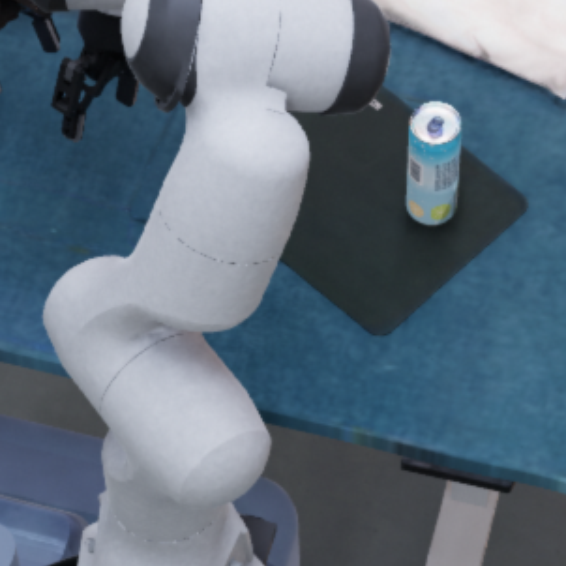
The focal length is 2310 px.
Along the viewing direction, how far away is the surface at x=550, y=44 (m)? Format: JSON
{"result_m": 2.59}
Along the viewing direction, how far away is the surface at x=169, y=514 (m)? Format: JSON
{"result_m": 2.08}
Along the viewing direction, how far away is the blue drink can seen at x=441, y=163 (m)? Format: JSON
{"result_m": 2.40}
Along the viewing direction, how far away is the surface at x=120, y=387 (m)? Format: JSON
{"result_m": 1.95}
Along the viewing direction, how far away is the surface at x=147, y=75 (m)? Format: JSON
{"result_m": 1.81}
